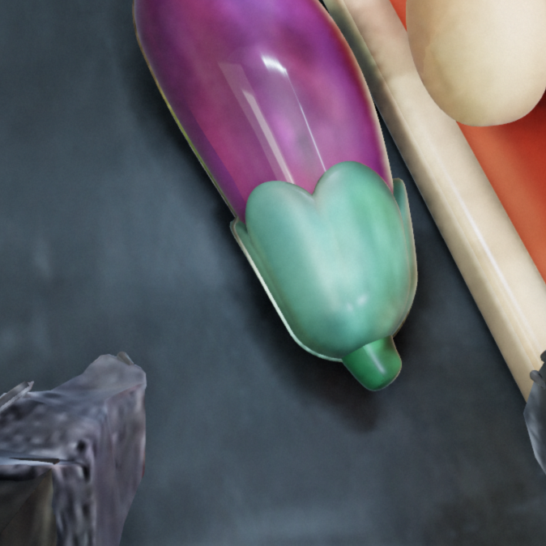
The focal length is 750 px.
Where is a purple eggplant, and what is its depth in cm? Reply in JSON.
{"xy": [202, 19], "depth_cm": 12.3}
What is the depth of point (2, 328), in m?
0.134
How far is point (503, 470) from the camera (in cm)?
12.7
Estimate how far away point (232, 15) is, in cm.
12.1
